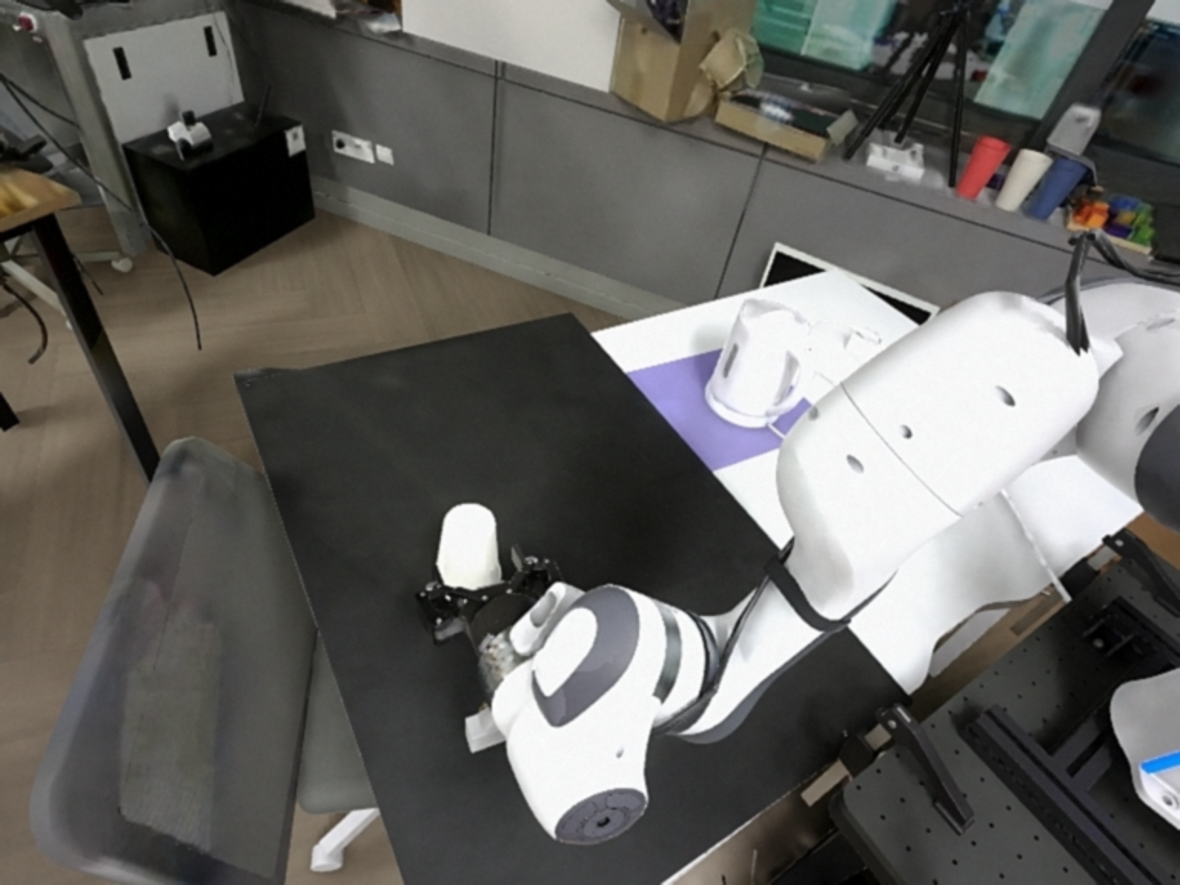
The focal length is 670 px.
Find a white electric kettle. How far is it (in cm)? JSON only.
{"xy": [749, 384], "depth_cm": 110.8}
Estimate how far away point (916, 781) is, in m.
0.669
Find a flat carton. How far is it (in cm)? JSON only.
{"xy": [749, 123], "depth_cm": 203.0}
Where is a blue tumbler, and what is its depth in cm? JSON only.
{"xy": [1059, 171], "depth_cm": 182.7}
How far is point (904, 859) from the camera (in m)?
0.616
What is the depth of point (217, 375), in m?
2.082
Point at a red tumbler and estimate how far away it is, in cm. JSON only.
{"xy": [982, 169], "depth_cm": 188.7}
